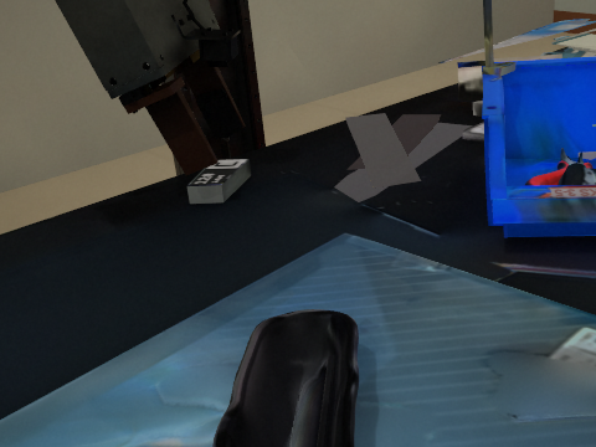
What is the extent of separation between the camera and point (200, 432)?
1.169ft

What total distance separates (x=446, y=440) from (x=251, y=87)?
3.221ft

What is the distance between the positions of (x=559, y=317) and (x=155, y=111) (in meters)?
0.313

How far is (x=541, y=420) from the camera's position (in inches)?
13.28

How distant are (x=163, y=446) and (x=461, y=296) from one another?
0.184 meters

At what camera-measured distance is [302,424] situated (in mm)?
350

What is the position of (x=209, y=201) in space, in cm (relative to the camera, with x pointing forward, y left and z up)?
(61.8, 6.8, 1.7)

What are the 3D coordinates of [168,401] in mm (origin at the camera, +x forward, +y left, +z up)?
(380, 61, -84)

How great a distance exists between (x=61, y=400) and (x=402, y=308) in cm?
18.2

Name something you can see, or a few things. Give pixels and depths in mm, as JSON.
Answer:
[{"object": "small box", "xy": [226, 180], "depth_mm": 619}, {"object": "printed cards", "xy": [590, 40], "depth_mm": 799}, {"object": "translucent strip", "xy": [389, 170], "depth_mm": 634}]

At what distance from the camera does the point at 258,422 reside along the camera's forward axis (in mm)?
344

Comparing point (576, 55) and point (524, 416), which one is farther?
point (576, 55)

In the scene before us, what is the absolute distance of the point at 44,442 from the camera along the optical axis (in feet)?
1.189

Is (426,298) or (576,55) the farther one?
(576,55)

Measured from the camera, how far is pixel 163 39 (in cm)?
54.8

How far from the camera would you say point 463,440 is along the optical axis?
33.2 cm

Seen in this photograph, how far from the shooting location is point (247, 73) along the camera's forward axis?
125.1 cm
